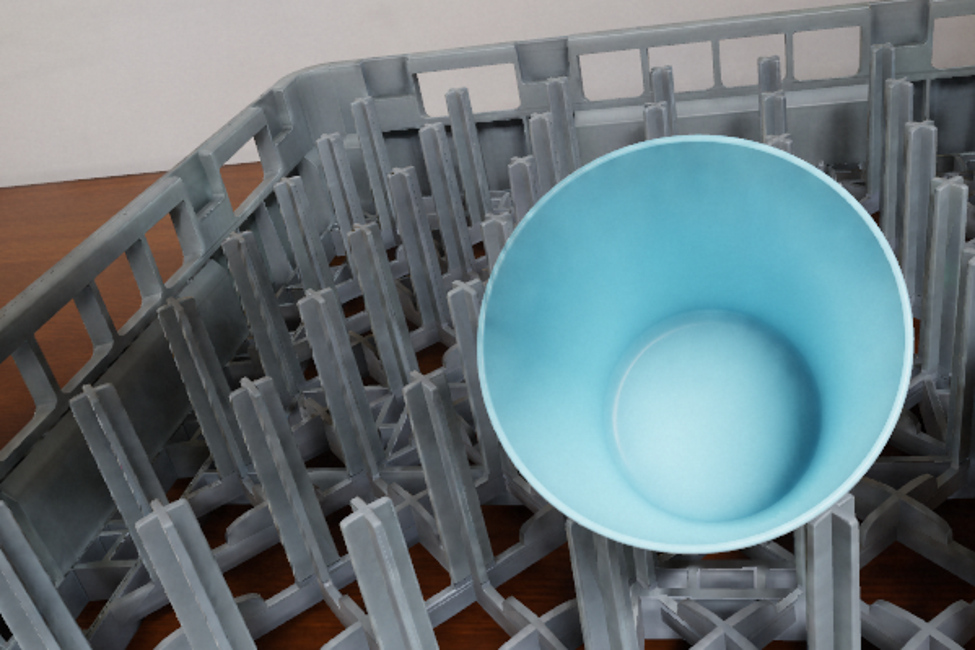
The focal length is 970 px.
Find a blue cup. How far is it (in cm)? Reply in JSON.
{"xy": [606, 338], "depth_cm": 23.9}
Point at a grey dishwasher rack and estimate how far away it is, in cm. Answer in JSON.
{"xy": [137, 398], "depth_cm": 38.5}
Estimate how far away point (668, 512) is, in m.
0.238
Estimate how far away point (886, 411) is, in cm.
16.4
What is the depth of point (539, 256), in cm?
19.4
